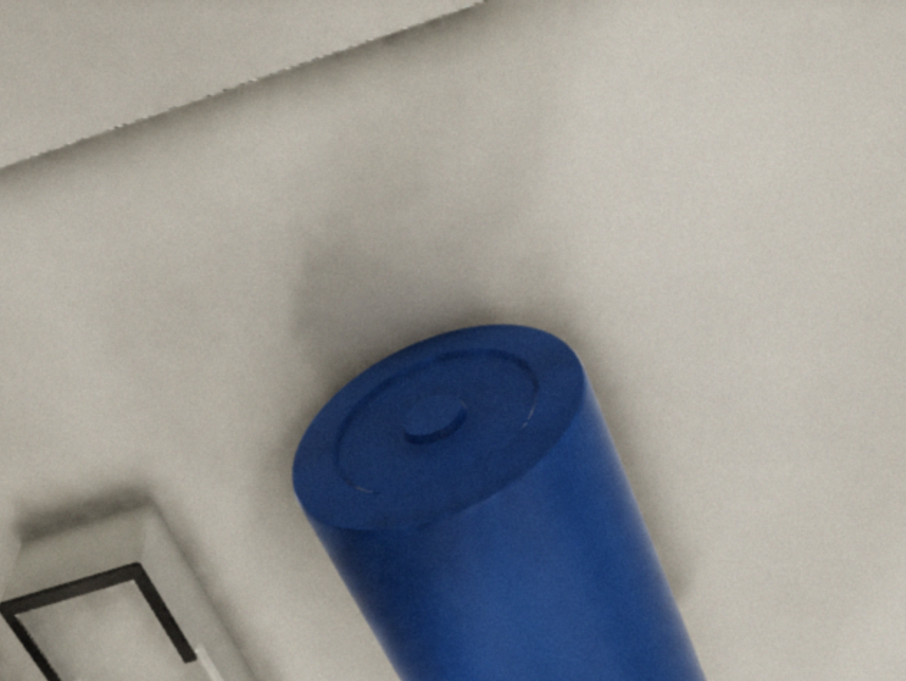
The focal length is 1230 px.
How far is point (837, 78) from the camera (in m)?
0.131
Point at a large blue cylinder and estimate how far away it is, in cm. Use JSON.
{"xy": [433, 530], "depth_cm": 11.6}
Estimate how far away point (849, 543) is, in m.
0.165
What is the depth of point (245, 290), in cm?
14.0
